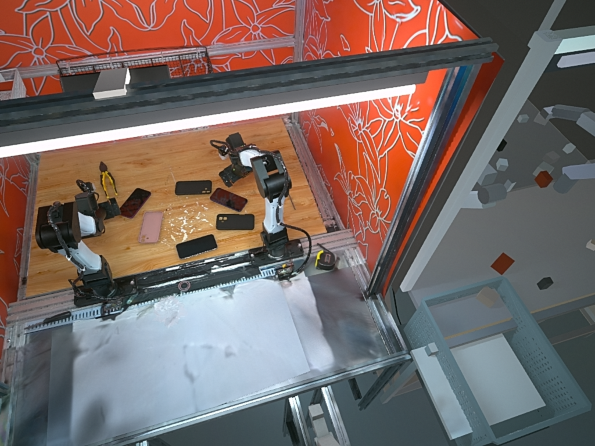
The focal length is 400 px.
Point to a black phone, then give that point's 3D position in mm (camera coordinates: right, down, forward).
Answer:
(223, 200), at (-302, -94, 1651)

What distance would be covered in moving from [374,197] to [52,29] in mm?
1266

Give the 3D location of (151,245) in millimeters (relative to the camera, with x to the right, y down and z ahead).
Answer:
(-552, 87, 1517)

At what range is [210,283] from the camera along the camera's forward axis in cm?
143.3

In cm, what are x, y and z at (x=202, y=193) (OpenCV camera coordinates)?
(-39.4, -12.4, 166.3)

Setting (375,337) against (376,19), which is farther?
(375,337)

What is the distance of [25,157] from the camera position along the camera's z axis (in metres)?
1.75

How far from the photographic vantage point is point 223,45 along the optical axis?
162.4 cm

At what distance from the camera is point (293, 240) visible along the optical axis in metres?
1.54

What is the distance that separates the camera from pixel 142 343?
4.253 feet

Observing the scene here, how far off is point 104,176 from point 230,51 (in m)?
0.74

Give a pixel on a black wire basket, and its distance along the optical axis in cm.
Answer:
[60, 73], 147.7 cm

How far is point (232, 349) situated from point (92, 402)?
431mm

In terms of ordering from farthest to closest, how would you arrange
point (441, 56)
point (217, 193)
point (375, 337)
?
point (217, 193)
point (375, 337)
point (441, 56)

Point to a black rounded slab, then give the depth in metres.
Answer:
(243,219), 1.605 metres

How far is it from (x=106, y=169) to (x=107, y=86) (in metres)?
1.28

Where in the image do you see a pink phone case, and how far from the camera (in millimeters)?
(149, 230), 1552 millimeters

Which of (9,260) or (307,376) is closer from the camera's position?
(307,376)

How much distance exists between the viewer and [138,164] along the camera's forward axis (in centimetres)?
175.9

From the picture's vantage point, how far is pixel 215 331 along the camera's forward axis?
1330mm

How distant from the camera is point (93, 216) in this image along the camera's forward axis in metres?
1.30
